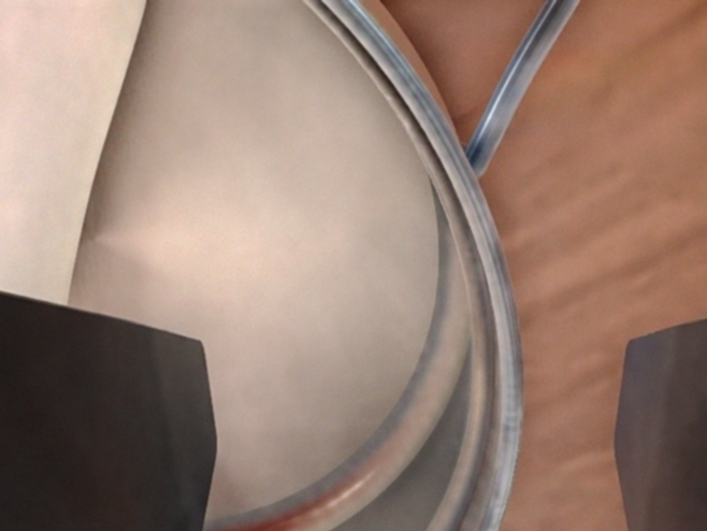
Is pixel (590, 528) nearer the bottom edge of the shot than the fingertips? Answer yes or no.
Yes.
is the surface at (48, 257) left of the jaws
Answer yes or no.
Yes.
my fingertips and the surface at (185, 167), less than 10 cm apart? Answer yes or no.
Yes.
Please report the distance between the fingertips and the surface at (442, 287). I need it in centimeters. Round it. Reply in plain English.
Right now, the surface at (442, 287) is 4 cm from the gripper tips.
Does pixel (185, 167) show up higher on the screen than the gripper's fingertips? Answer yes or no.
Yes.
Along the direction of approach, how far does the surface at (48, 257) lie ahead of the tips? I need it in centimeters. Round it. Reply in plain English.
Moving straight along its axis, the tool tip reaches the level of the surface at (48, 257) after 2 cm.
